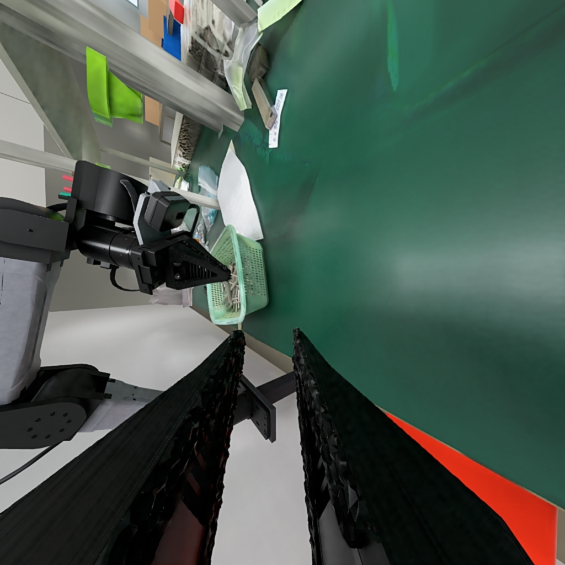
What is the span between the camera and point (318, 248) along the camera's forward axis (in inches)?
11.56

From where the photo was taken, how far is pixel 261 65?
1.295 ft

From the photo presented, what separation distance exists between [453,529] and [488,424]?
0.217 metres

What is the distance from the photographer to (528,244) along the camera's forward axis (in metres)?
0.132

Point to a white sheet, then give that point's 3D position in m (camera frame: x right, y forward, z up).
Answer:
(238, 216), at (-0.137, 0.539, 0.208)

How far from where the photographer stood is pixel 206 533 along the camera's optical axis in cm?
5.1

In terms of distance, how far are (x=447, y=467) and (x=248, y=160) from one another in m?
0.913

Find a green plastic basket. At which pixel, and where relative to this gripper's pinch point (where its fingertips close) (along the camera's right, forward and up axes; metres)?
[238, 239], offset (-0.089, 0.284, 0.126)

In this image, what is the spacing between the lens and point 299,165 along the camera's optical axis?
0.327 metres

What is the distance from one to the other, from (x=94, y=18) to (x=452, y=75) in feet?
2.013

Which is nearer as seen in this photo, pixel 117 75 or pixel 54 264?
pixel 54 264

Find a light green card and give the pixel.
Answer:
[281, 6]

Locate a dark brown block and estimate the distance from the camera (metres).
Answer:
(261, 67), 0.399 metres

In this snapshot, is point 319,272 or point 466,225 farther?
point 319,272

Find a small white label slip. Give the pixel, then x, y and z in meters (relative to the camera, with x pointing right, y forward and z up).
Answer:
(276, 127), at (-0.013, 0.378, 0.341)

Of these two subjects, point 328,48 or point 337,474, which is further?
point 328,48

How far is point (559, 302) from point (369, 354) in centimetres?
15.6

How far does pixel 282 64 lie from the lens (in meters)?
0.365

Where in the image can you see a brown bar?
(266,110)

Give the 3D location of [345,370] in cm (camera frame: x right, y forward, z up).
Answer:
(9.3, 25.7, -13.1)

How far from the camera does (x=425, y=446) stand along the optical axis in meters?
0.426

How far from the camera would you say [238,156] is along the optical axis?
544mm

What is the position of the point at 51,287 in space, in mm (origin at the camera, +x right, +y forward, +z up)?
(-310, 231, -7)
